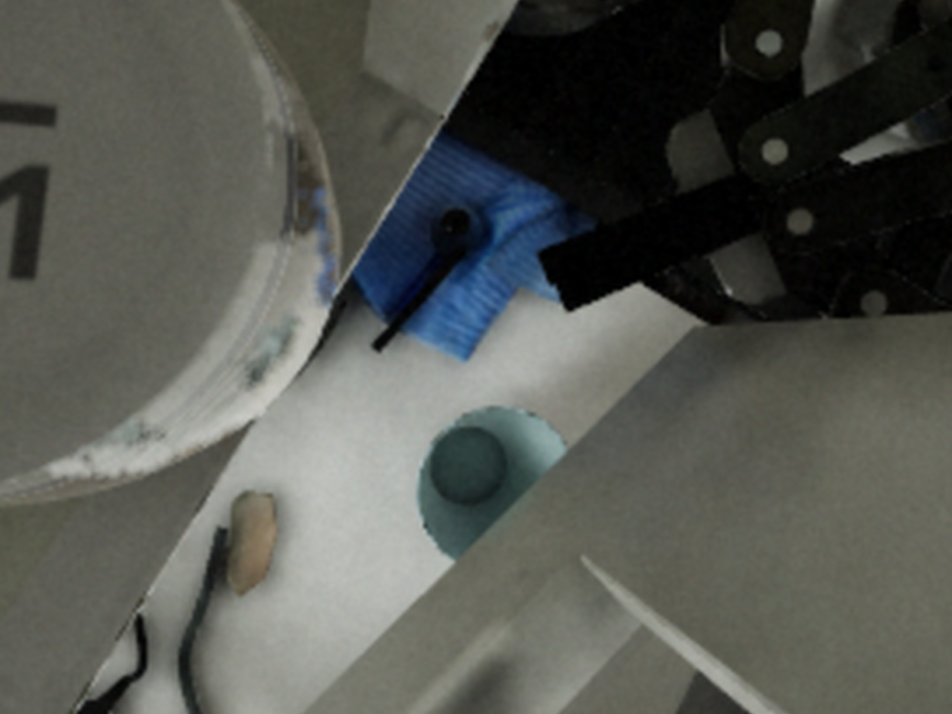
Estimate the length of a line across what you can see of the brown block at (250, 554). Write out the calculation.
Physical span: about 5.8 cm
Edge pixels: (248, 591), (255, 493)
Span in the image = sqrt((255 - 248)^2 + (591 - 493)^2) = 98 px
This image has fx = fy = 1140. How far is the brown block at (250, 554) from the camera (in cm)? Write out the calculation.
Distance = focal length * physical span / span in the image = 1140 * 5.8 / 98 = 67.5 cm
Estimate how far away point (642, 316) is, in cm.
77.7
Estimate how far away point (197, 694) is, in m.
0.684
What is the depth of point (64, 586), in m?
0.216
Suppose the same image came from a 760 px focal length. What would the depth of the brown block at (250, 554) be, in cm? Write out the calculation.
Distance = focal length * physical span / span in the image = 760 * 5.8 / 98 = 45.0 cm
